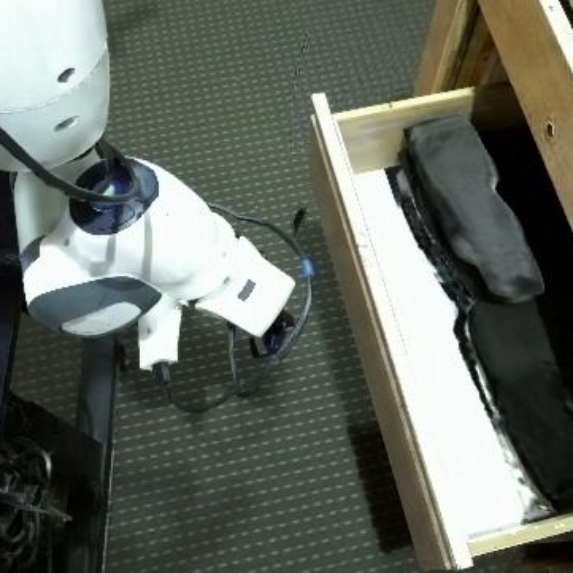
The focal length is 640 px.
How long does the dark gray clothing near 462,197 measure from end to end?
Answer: About 0.295 m
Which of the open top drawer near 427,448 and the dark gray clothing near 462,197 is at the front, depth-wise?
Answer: The open top drawer
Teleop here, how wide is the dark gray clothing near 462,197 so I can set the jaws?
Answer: About 0.090 m
